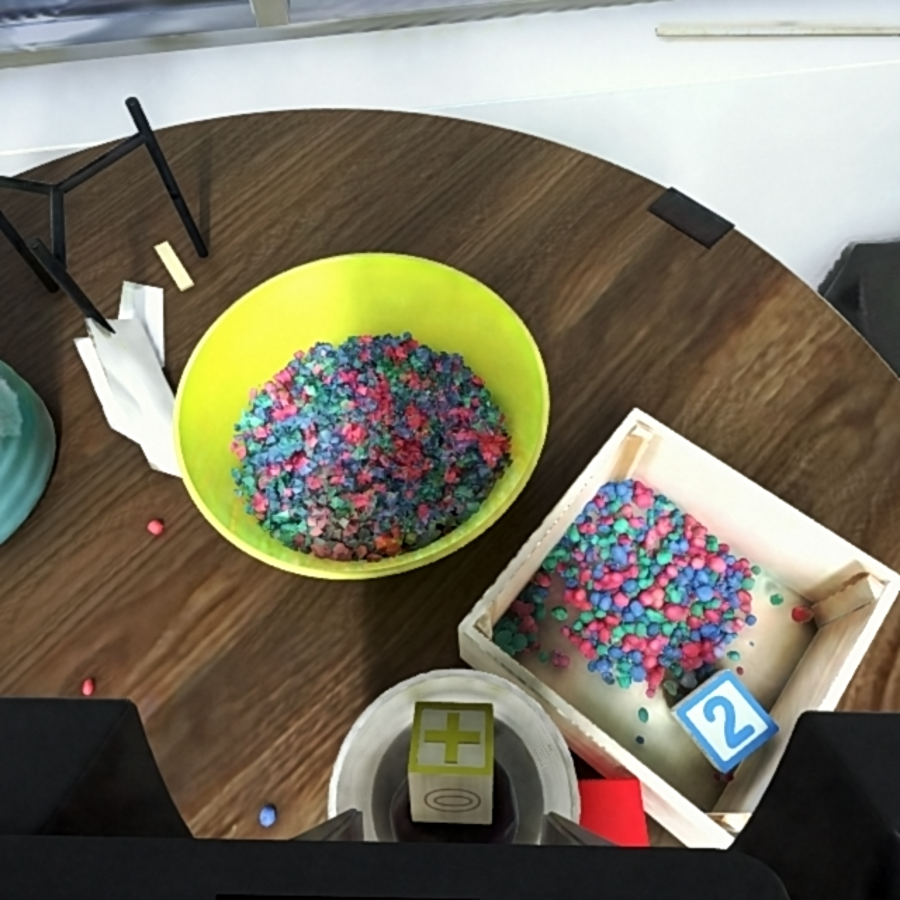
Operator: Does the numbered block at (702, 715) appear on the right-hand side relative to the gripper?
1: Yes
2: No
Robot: 1
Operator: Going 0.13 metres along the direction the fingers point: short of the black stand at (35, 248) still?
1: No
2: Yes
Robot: 2
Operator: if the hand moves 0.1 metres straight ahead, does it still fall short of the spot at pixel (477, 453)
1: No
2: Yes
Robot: 2
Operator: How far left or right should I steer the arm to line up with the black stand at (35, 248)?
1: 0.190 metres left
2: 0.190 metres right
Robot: 1
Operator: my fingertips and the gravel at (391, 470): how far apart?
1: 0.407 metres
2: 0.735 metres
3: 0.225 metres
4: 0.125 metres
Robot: 3
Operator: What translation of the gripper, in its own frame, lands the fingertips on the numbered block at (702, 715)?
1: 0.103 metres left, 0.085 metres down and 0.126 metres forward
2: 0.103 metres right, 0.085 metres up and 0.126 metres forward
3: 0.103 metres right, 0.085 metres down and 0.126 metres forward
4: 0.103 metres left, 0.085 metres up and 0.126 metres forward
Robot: 3
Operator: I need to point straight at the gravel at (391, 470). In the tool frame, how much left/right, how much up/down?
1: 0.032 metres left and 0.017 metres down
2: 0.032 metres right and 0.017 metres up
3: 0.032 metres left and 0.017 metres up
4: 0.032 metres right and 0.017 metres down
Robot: 1
